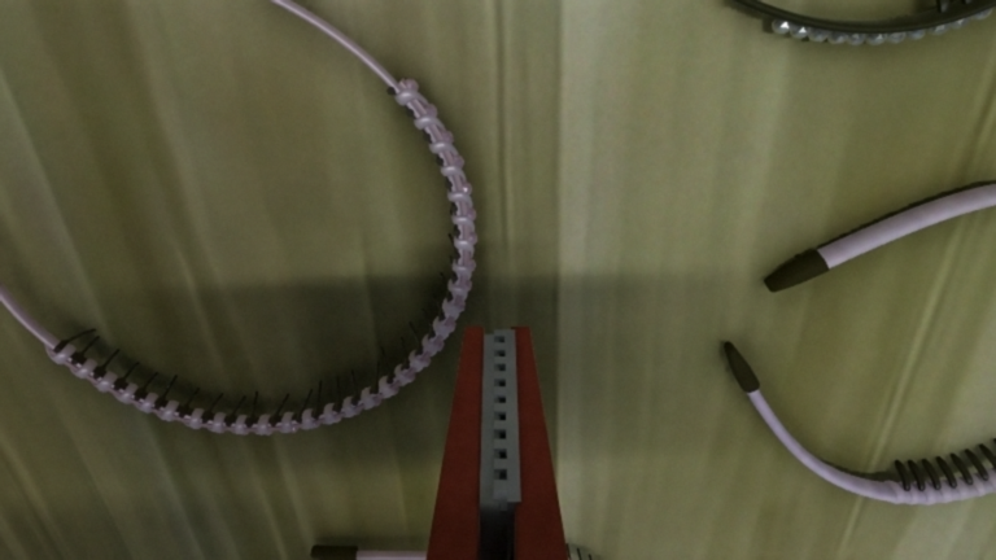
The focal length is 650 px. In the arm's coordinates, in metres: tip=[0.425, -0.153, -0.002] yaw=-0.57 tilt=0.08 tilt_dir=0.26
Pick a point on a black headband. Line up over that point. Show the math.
Black headband: at (961, 13)
Spot straight below the gripper: (484, 224)
Offset right in the image: about 0.114 m
Offset up in the image: about 0.059 m
Image right, in the arm's axes = (cos(yaw), sin(yaw)) = (cos(-0.57), sin(-0.57)) = (0.842, -0.540)
Image up, in the arm's axes = (-sin(yaw), cos(yaw)) = (0.540, 0.842)
Move = offset right * image right + offset up * image up = 0.114 * (0.842, -0.540) + 0.059 * (0.540, 0.842) = (0.128, -0.012) m
Target = tip + move = (0.425, -0.153) + (0.128, -0.012) = (0.553, -0.165) m
Distance to move = sqrt(0.128^2 + (-0.012)^2) = 0.129 m
Lined up already (within 0.02 m)? 0.129 >= 0.02, so no
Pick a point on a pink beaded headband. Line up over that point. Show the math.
Pink beaded headband: at (445, 320)
Spot straight below the gripper: (484, 224)
Offset right in the image: about -0.012 m
Offset up in the image: about -0.023 m
Image right, in the arm's axes = (cos(yaw), sin(yaw)) = (cos(-0.57), sin(-0.57)) = (0.842, -0.540)
Image up, in the arm's axes = (-sin(yaw), cos(yaw)) = (0.540, 0.842)
Move = offset right * image right + offset up * image up = -0.012 * (0.842, -0.540) + (-0.023) * (0.540, 0.842) = (-0.023, -0.013) m
Target = tip + move = (0.425, -0.153) + (-0.023, -0.013) = (0.402, -0.166) m
Distance to move = sqrt((-0.023)^2 + (-0.013)^2) = 0.026 m
Lined up already (within 0.02 m)? 0.026 >= 0.02, so no
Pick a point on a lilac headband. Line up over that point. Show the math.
Lilac headband: at (914, 493)
Spot straight below the gripper: (484, 224)
Offset right in the image: about 0.159 m
Offset up in the image: about -0.109 m
Image right, in the arm's axes = (cos(yaw), sin(yaw)) = (cos(-0.57), sin(-0.57)) = (0.842, -0.540)
Image up, in the arm's axes = (-sin(yaw), cos(yaw)) = (0.540, 0.842)
Move = offset right * image right + offset up * image up = 0.159 * (0.842, -0.540) + (-0.109) * (0.540, 0.842) = (0.075, -0.178) m
Target = tip + move = (0.425, -0.153) + (0.075, -0.178) = (0.500, -0.331) m
Distance to move = sqrt(0.075^2 + (-0.178)^2) = 0.193 m
Lined up already (within 0.02 m)? 0.193 >= 0.02, so no
